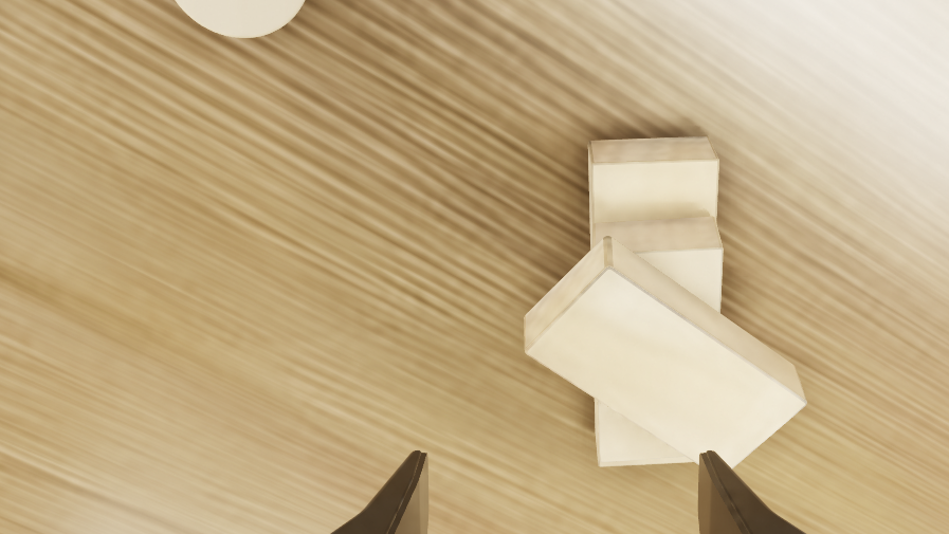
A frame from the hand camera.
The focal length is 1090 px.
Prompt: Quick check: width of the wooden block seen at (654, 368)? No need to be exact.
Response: approximately 3 cm

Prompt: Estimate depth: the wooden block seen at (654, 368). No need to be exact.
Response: approximately 24 cm

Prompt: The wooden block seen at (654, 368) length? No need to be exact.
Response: approximately 6 cm

